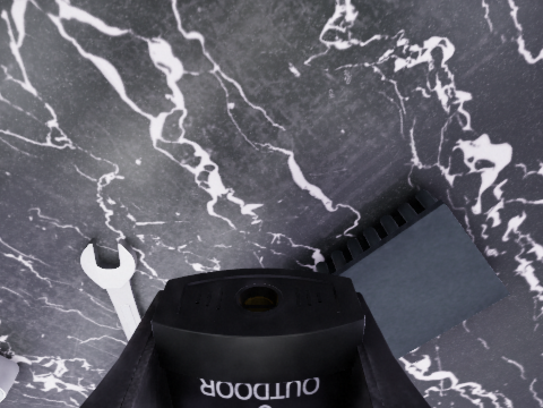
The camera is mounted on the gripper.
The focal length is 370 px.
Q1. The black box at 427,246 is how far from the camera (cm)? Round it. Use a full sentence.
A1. The z-distance from the camera to the black box at 427,246 is 23 centimetres.

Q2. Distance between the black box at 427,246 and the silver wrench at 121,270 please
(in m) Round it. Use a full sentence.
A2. The segment joining the black box at 427,246 and the silver wrench at 121,270 has a length of 0.19 metres.

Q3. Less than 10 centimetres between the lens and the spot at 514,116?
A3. No

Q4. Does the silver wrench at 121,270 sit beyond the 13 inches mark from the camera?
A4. No

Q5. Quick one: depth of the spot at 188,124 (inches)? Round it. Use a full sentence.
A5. The camera is separated from the spot at 188,124 by 8 inches.

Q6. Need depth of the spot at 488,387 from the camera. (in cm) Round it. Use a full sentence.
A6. The camera sees the spot at 488,387 at a depth of 36 centimetres.

